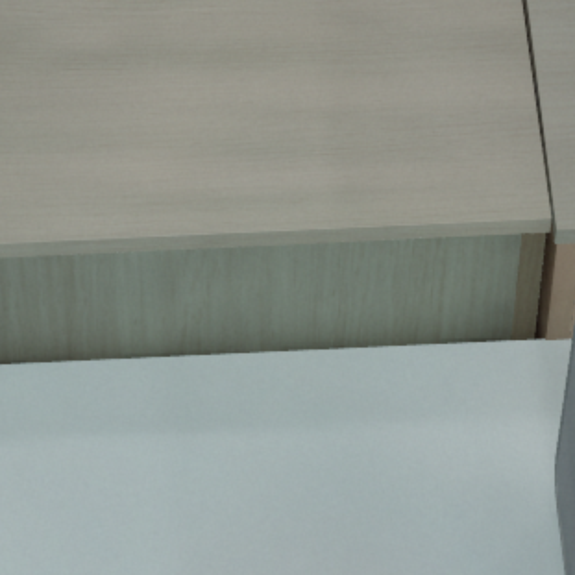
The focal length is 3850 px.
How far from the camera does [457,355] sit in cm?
297.5

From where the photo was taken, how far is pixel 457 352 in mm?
2978

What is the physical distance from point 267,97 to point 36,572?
40.4 centimetres

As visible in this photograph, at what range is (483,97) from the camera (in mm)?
2941

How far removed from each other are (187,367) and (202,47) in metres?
0.25

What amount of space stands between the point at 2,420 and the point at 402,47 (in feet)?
1.38

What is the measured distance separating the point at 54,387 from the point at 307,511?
224 millimetres

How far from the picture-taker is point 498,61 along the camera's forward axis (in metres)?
2.96

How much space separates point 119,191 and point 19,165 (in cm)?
7.9

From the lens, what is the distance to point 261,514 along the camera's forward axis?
2.89 m

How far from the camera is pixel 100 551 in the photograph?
112.81 inches

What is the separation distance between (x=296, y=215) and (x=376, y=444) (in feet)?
0.63

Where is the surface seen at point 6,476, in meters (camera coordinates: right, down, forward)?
(-0.212, 0.142, 2.904)

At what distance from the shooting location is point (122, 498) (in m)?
2.89

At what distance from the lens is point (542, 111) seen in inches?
115.39

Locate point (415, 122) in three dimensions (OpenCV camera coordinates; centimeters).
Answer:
(9.7, -12.5, 292.5)

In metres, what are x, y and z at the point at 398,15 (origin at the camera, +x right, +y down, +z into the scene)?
(0.086, -0.211, 2.988)

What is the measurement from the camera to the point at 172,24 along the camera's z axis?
2980 millimetres
